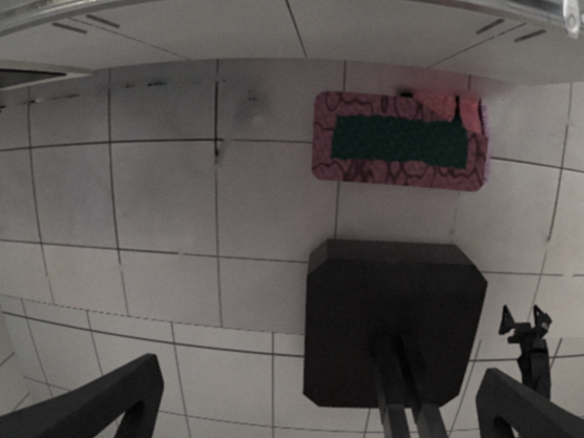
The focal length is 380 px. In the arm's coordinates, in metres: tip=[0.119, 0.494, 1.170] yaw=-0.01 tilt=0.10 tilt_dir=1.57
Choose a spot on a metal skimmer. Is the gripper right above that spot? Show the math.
Metal skimmer: at (572, 22)
Going straight down, the gripper lands at: (327, 140)
Offset right in the picture ≈ 0.237 m
Offset up in the picture ≈ 0.197 m
Picture right, in the arm's axes = (cos(yaw), sin(yaw)) = (cos(-0.01), sin(-0.01)) = (1.000, -0.010)
Picture up, in the arm's axes = (-sin(yaw), cos(yaw)) = (0.010, 1.000)
Move = offset right * picture right + offset up * picture up = 0.237 * (1.000, -0.010) + 0.197 * (0.010, 1.000) = (0.239, 0.195) m
New position = tip + move = (0.119, 0.494) + (0.239, 0.195) = (0.358, 0.689) m
Length of the move = sqrt(0.239^2 + 0.195^2) = 0.308 m
Lined up (within 0.02 m)? 0.308 >= 0.02, so no
